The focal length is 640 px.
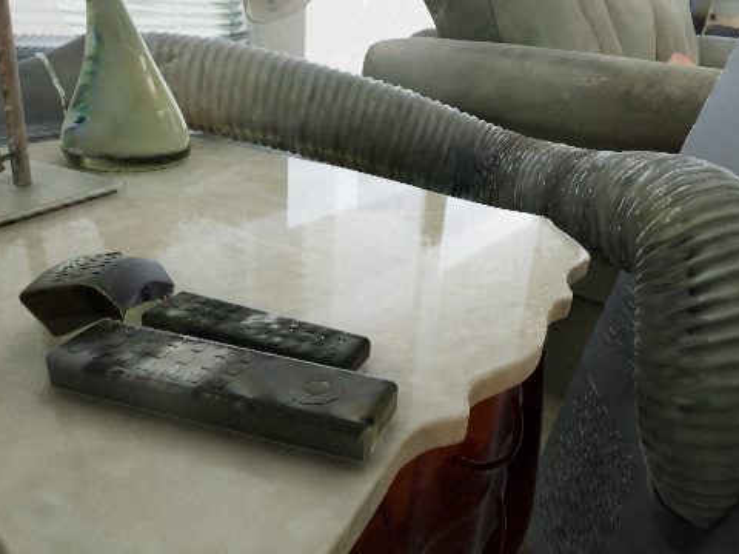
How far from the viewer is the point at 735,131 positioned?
0.684 metres

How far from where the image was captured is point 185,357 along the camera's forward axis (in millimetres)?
338

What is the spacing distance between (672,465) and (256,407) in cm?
41.0

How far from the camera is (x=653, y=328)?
0.533m

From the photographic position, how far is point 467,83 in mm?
1144

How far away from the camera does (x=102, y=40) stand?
2.304ft

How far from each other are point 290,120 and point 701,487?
636 mm

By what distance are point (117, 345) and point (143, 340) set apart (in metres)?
0.013

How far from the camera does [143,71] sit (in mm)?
719

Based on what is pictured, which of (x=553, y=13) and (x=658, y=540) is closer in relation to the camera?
(x=658, y=540)

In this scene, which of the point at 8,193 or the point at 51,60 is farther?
the point at 51,60

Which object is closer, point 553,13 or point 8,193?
point 8,193

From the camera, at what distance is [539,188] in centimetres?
75.0

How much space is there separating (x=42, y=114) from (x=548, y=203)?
2.328 ft

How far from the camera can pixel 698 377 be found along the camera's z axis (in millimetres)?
504

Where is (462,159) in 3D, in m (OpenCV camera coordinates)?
(0.124, -0.156, 0.839)

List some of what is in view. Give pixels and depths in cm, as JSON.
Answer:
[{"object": "desk lamp", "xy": [142, 123], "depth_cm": 71.9}, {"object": "dark grey remote control", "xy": [177, 380], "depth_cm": 32.0}, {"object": "grey exhaust hose", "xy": [692, 319], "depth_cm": 50.1}, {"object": "black handset", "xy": [139, 280], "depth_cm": 39.1}]

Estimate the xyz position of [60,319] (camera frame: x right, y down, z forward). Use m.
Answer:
(-0.172, 0.024, 0.363)
